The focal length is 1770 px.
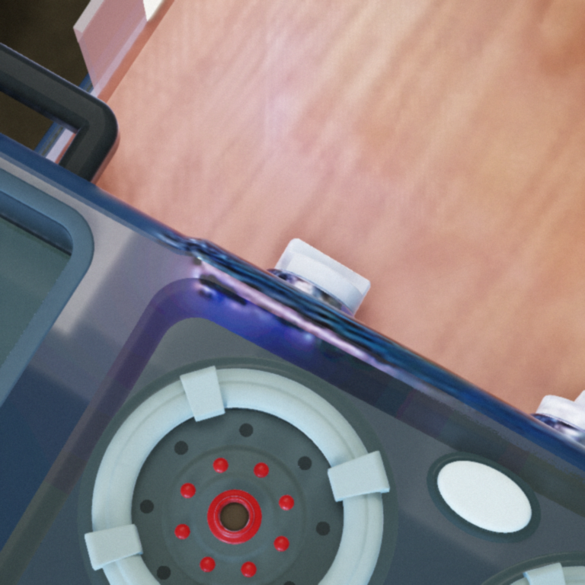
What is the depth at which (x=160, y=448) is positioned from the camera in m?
0.512

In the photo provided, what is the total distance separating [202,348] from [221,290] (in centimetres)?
1.8

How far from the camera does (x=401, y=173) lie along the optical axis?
57.5 centimetres

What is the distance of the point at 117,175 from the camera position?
575mm

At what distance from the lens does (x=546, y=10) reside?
0.587 metres

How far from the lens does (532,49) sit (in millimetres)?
584

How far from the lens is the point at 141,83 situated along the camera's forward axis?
582mm

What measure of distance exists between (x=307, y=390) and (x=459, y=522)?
0.058 m

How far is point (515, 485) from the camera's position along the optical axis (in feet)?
1.663

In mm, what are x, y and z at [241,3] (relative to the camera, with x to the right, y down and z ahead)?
(-17, -96, 588)

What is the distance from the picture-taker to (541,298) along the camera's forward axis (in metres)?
0.565

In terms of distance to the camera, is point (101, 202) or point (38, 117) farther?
point (38, 117)

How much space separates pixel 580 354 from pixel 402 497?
0.288 feet

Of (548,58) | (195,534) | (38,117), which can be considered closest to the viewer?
(195,534)

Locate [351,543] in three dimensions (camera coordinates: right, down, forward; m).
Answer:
(0.017, 0.071, 0.499)

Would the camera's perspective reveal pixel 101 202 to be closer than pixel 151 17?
Yes

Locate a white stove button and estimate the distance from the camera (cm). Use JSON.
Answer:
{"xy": [480, 490], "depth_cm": 50.6}

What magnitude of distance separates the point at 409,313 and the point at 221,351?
74mm
